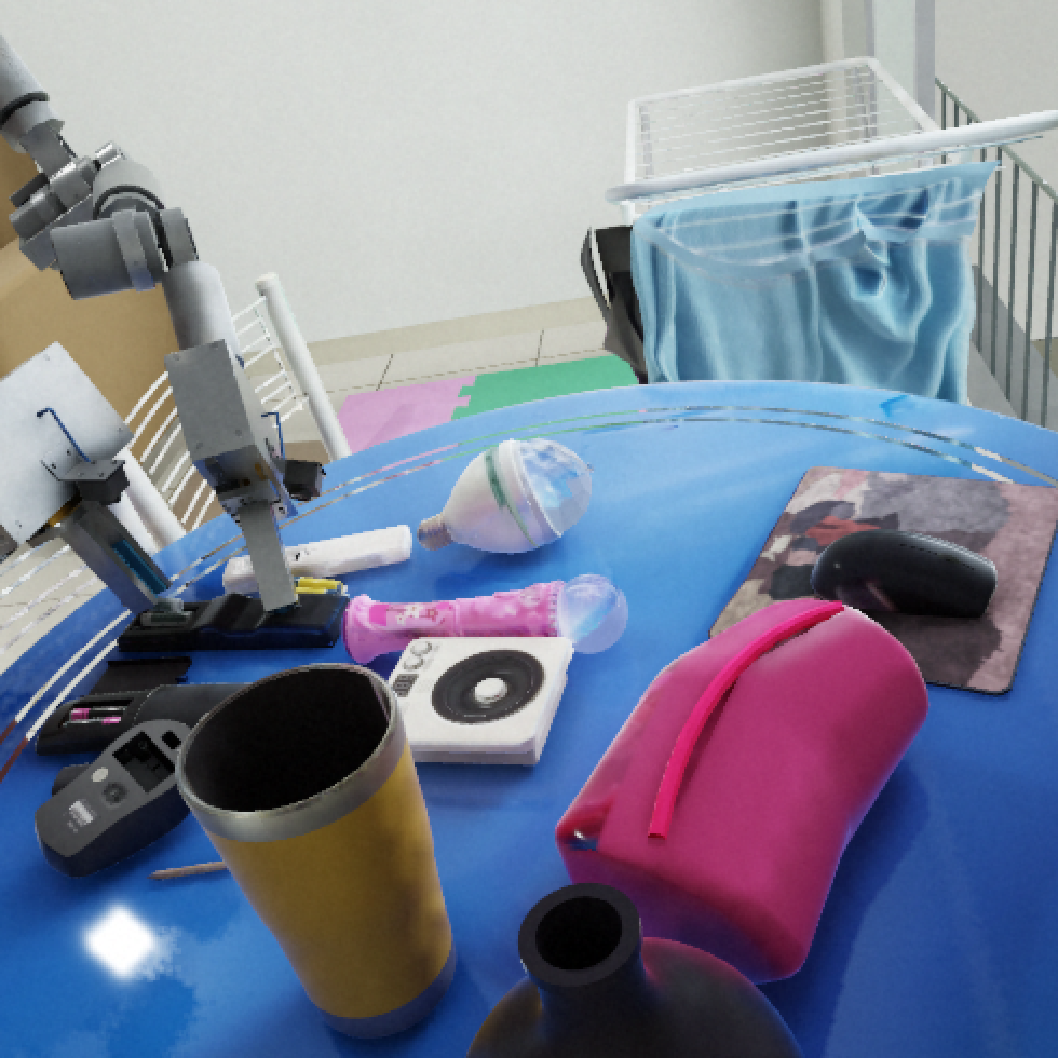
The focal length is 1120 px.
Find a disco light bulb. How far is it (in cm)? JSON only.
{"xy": [519, 508], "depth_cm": 78.8}
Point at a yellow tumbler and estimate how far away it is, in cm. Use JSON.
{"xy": [335, 879], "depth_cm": 44.4}
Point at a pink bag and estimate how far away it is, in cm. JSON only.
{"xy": [748, 745], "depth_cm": 49.7}
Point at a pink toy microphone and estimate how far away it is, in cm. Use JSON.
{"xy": [579, 605], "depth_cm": 69.4}
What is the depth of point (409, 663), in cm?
70.4
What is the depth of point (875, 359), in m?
1.384
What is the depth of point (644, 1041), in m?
0.339
